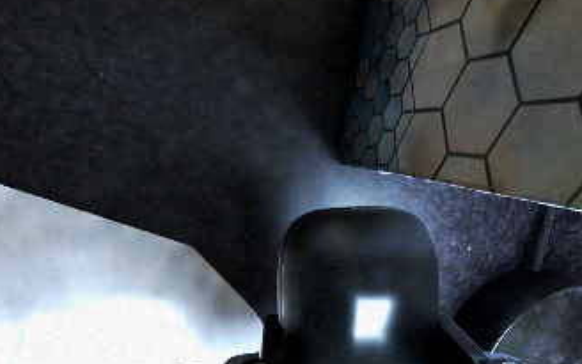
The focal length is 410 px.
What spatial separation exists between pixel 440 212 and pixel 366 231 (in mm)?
106

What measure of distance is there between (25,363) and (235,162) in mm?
122

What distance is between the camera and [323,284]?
0.431 ft

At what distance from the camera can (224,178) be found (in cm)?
19.2

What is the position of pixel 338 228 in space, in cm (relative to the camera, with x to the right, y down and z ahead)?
(1.5, 1.6, 13.6)

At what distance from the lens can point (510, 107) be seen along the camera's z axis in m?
0.11

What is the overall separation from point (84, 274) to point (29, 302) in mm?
24

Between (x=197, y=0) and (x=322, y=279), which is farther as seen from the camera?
(x=197, y=0)

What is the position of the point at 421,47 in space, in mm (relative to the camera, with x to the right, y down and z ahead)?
(45, -47, 151)

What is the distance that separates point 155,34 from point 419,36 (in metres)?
0.11

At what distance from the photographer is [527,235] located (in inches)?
9.69

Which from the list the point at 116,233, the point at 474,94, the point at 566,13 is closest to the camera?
the point at 566,13

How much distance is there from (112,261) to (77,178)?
3.9 cm

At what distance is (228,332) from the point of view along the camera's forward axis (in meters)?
0.19

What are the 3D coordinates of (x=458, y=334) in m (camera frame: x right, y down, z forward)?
(0.056, 0.052, 0.138)

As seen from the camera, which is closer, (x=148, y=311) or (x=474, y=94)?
(x=474, y=94)

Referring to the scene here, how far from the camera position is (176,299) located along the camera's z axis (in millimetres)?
182

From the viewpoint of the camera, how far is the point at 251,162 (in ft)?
0.64

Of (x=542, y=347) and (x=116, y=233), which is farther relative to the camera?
(x=542, y=347)

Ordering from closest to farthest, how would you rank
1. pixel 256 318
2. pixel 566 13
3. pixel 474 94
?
pixel 566 13 < pixel 474 94 < pixel 256 318

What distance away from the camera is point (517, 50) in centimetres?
10.9

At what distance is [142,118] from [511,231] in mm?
210

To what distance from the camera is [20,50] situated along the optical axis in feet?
0.54
